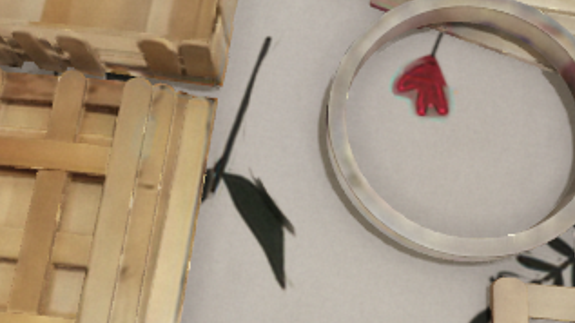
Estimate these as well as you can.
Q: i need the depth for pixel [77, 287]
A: 179 millimetres
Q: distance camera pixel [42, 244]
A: 175 millimetres
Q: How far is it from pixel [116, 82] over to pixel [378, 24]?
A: 82 millimetres
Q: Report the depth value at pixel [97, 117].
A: 193 millimetres
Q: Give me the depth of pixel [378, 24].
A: 196 millimetres
